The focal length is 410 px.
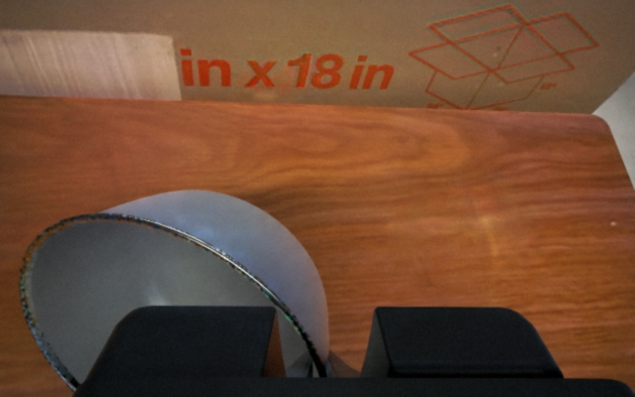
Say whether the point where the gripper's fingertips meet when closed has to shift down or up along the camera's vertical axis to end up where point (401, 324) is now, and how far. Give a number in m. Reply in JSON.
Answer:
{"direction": "up", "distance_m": 0.047}

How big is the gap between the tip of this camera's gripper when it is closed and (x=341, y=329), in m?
0.085

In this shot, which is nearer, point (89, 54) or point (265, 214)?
point (265, 214)

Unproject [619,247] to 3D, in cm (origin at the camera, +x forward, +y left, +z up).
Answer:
(30.3, -22.3, -3.6)

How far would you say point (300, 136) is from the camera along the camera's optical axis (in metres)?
0.283

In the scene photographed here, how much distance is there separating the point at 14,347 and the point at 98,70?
0.173 m

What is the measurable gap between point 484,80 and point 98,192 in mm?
302

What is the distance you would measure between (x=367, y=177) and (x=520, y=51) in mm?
167

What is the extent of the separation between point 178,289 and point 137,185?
84 mm

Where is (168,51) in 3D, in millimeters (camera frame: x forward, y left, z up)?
(270, 98, 97)

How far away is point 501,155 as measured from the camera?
31.3 cm

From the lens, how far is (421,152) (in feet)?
0.980

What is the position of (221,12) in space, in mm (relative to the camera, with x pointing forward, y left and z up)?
(254, 59, 115)

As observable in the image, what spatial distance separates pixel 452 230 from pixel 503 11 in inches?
6.28

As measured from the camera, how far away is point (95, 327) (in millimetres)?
179

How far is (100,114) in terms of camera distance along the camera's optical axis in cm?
26.0

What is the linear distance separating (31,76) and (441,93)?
0.302 meters

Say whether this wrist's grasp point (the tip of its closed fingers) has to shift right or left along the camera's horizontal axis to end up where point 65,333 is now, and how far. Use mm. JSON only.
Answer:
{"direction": "left", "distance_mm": 103}

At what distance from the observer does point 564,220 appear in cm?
30.2

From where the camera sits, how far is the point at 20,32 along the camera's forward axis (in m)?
0.242

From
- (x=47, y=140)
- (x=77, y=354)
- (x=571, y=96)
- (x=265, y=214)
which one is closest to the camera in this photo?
(x=265, y=214)

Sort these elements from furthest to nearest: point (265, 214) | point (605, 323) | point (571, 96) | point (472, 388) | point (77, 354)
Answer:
point (571, 96) → point (605, 323) → point (77, 354) → point (265, 214) → point (472, 388)

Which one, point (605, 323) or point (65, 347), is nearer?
point (65, 347)

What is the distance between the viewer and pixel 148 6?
9.61 inches

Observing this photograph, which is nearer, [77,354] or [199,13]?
[77,354]

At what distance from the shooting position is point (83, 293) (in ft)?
0.566

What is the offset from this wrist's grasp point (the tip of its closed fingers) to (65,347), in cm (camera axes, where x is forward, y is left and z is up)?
(1.0, 10.3, 0.1)
